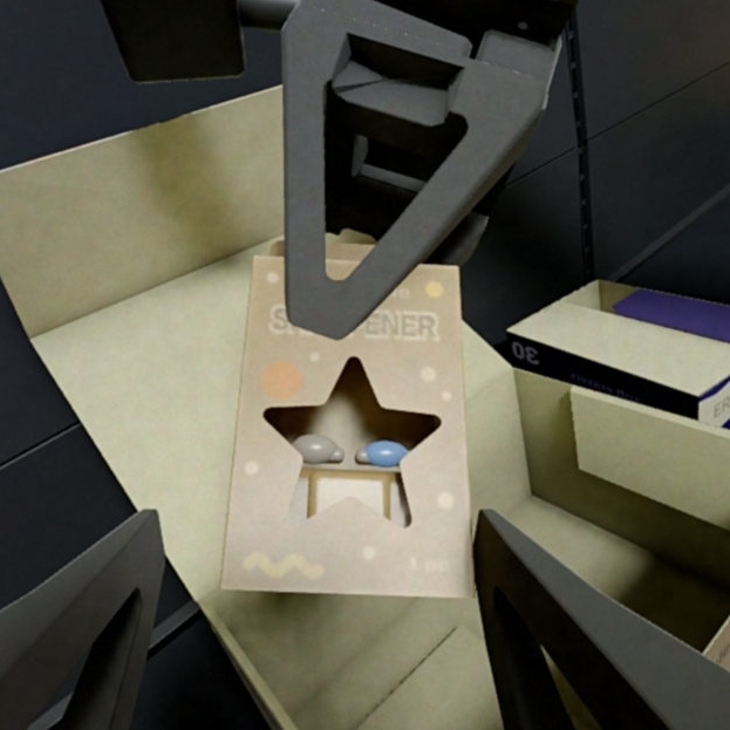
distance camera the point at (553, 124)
Approx. 506 mm

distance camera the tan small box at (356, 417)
Approx. 155 mm

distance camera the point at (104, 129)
Approx. 279 mm

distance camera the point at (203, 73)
Approx. 196 mm

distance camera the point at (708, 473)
Approx. 255 mm

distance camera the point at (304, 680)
Approx. 284 mm

